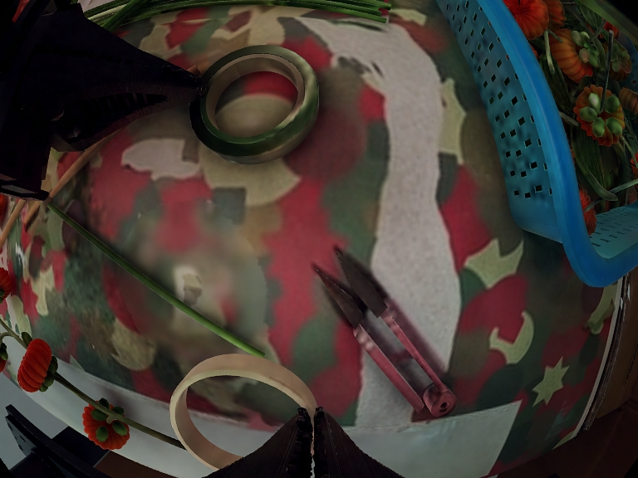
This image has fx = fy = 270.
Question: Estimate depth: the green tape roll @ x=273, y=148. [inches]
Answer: ~4.2 inches

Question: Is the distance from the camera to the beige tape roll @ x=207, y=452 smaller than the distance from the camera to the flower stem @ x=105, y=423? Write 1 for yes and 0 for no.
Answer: 1

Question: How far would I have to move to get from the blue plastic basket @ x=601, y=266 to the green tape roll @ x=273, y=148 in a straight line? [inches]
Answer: ~5.5 inches

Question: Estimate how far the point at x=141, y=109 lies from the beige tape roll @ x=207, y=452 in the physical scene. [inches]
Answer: ~5.8 inches

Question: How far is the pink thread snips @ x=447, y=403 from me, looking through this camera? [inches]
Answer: ~4.3 inches

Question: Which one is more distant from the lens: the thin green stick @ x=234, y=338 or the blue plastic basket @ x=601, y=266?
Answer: the thin green stick

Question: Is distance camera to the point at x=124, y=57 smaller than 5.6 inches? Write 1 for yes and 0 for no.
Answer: 1

